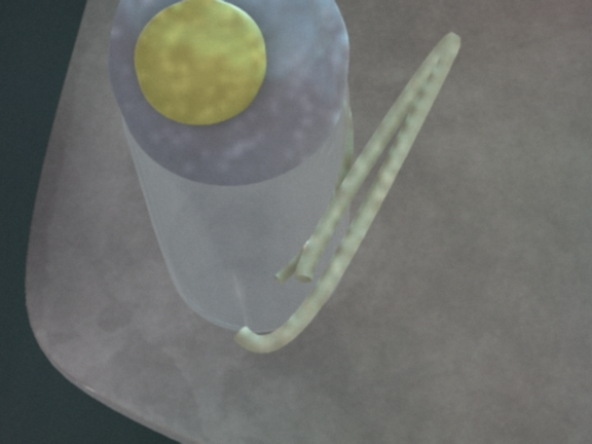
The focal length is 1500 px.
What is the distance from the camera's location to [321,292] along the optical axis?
1.605 ft

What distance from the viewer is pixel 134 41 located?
18.36 inches

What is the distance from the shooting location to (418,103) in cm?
51.7

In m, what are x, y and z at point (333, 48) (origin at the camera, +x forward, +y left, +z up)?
(0.467, -0.012, 0.054)

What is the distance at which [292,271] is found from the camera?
50.5 cm

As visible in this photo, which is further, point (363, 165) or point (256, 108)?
point (363, 165)

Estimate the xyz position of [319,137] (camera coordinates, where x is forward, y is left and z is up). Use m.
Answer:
(0.481, -0.007, 0.027)

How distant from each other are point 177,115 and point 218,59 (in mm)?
22

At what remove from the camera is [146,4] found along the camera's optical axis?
0.470 metres

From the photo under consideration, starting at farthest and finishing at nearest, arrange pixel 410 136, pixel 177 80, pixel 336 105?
pixel 410 136 > pixel 336 105 > pixel 177 80

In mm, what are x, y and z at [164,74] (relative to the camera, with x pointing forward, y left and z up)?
(444, 39, 44)

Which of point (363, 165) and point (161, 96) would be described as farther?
point (363, 165)

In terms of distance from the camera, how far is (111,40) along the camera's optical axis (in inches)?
18.56

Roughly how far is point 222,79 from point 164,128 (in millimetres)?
30

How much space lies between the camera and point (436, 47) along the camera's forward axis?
52.7 centimetres

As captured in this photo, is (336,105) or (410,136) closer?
(336,105)

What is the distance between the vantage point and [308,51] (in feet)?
1.517

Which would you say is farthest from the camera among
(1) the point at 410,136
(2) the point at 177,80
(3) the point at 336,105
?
(1) the point at 410,136

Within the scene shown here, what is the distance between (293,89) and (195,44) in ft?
0.112

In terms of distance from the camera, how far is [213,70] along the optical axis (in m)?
0.444

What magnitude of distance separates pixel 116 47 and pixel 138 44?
0.053 feet

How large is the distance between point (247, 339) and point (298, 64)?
91mm

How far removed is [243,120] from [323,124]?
0.032 m
